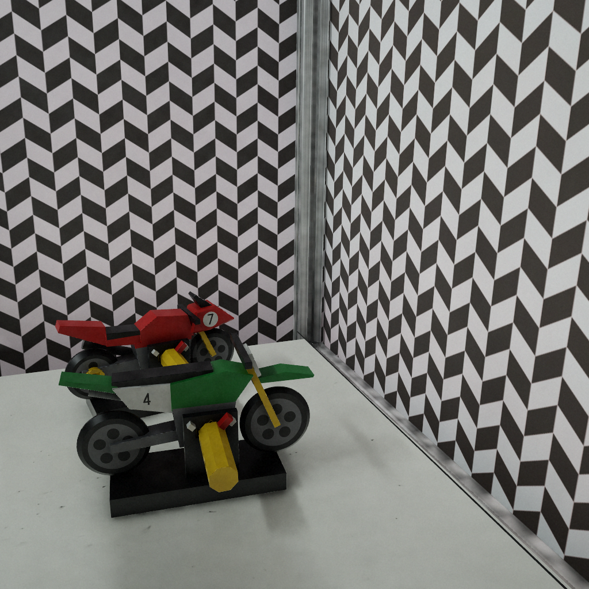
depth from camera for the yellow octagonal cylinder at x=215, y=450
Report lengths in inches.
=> 15.3 inches
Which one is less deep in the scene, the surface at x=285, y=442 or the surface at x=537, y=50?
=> The surface at x=537, y=50
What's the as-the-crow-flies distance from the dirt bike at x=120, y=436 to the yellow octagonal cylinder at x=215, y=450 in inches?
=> 3.0 inches
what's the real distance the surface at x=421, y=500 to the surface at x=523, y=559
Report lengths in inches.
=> 3.0 inches
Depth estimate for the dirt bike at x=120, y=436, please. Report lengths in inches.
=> 16.5 inches
